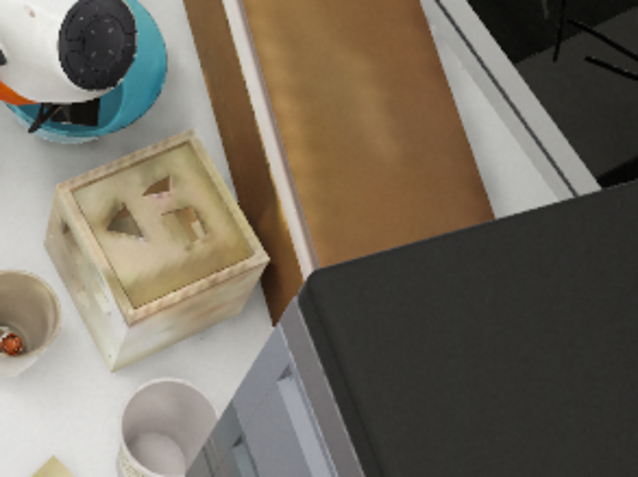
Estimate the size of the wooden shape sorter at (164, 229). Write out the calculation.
Physical size ≈ 12.0 cm
Edges: (133, 167), (191, 283)
Size in the image = sqrt((191 - 133)^2 + (283 - 167)^2) = 130 px
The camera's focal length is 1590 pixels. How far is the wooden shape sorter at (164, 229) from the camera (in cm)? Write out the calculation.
Depth = focal length * physical size / size in the image = 1590 * 12.0 / 130 = 146.8 cm
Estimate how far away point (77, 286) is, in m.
1.482
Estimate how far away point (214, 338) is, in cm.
151.3
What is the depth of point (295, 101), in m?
1.467
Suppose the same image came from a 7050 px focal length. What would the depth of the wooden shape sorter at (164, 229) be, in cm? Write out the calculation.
Depth = focal length * physical size / size in the image = 7050 * 12.0 / 130 = 650.8 cm
